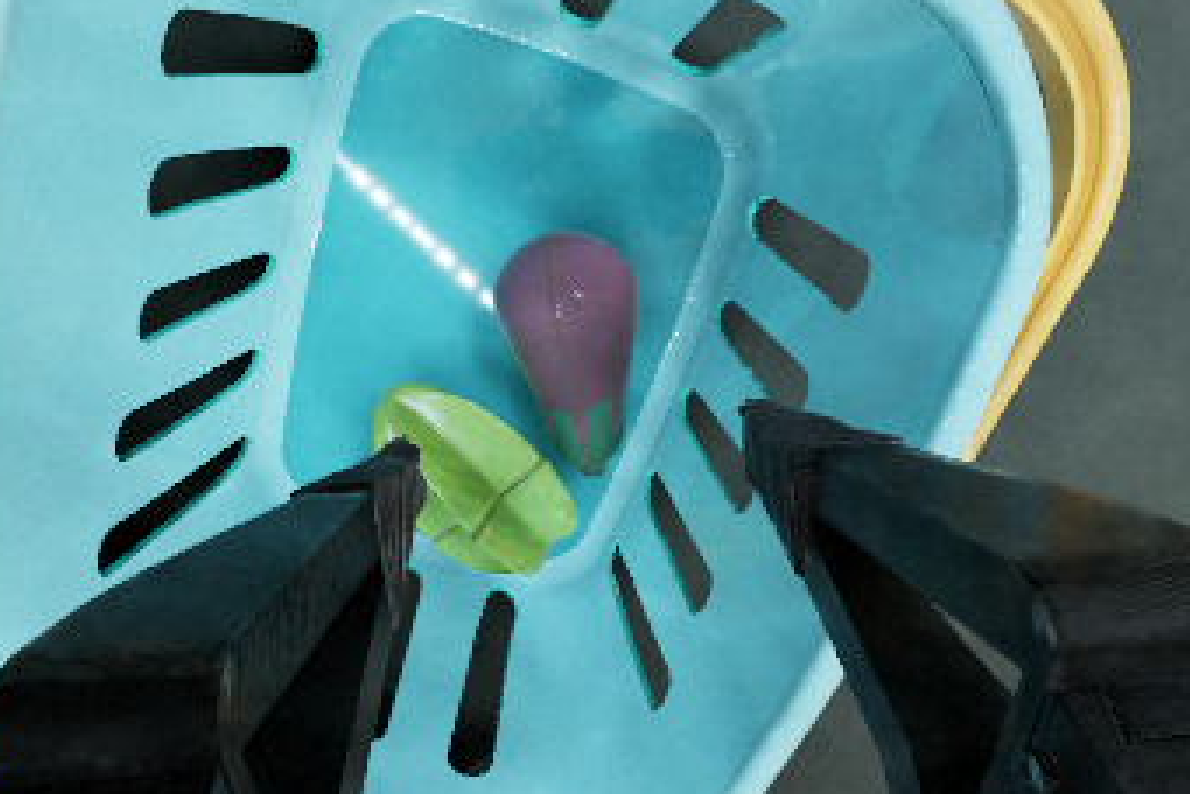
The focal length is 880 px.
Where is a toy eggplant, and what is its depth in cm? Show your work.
Position in the image: (558, 323)
Opposite edges: (514, 355), (632, 355)
Size in the image = 632 - 514 = 118 px
Real size ~ 3.5 cm
Depth = focal length * real size / size in the image = 880 * 3.5 / 118 = 26.1 cm
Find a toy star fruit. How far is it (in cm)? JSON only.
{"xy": [509, 522], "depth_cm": 27.6}
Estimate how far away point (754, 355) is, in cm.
29.3
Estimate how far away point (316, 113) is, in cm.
25.2
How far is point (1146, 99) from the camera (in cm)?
26.0
